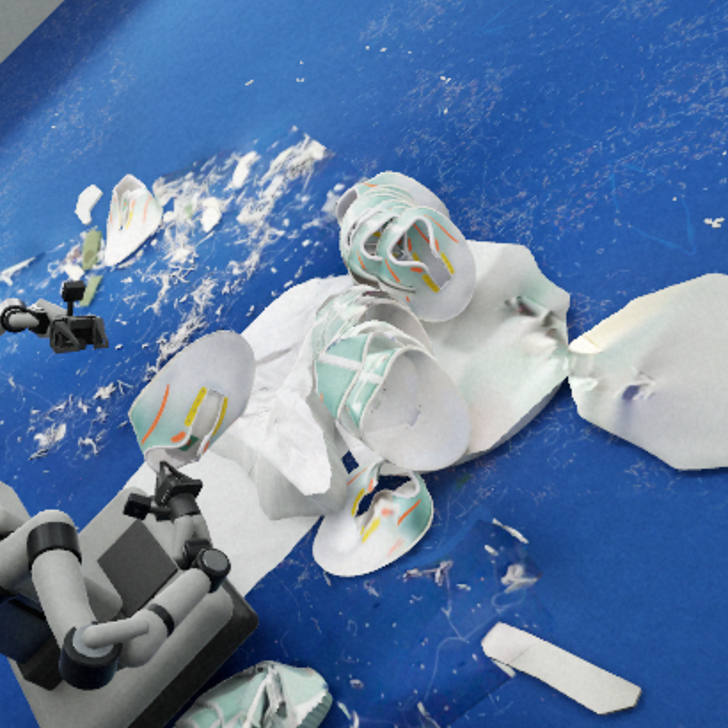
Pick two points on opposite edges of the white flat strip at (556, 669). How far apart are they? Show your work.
True size ≈ 28.5 cm
Edge pixels: (486, 634), (633, 708)
Size in the image = √((633 - 486)² + (708 - 634)²) = 165 px
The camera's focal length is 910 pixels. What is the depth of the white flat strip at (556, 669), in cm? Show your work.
Distance = focal length · true size / size in the image = 910 · 28.5 / 165 = 157.2 cm
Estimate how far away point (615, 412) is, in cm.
177.4
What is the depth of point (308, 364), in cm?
209.7
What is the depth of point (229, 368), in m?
1.739
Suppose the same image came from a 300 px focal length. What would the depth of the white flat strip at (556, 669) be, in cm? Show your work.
Distance = focal length · true size / size in the image = 300 · 28.5 / 165 = 51.8 cm
